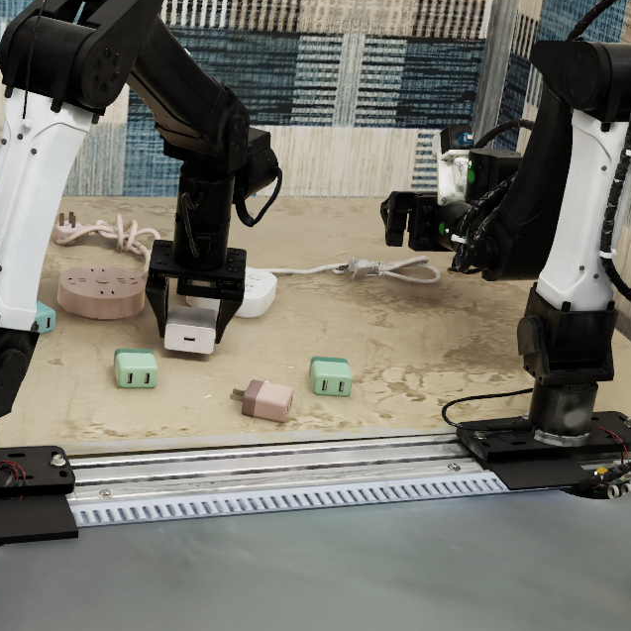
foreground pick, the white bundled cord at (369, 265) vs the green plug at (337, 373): The green plug.
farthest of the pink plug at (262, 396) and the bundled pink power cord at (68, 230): The bundled pink power cord.
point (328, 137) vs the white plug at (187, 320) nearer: The white plug at (187, 320).
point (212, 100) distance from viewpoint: 1.3 meters.
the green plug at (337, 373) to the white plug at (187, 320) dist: 0.2 meters.
